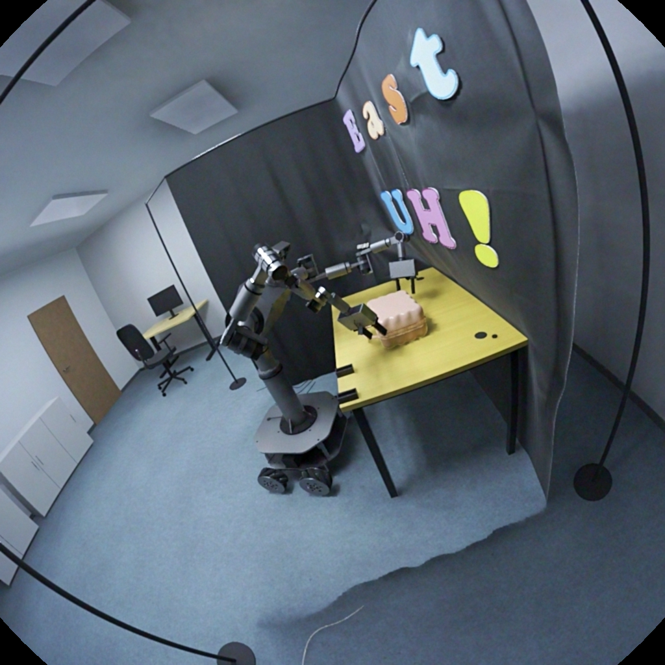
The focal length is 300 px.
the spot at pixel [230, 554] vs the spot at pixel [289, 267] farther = The spot at pixel [289, 267].
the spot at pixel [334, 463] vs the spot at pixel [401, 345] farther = The spot at pixel [334, 463].
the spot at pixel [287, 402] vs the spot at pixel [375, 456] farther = The spot at pixel [287, 402].
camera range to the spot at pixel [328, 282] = 241 cm.
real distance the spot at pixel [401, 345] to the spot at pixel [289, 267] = 132 cm.
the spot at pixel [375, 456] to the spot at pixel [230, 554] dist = 107 cm.
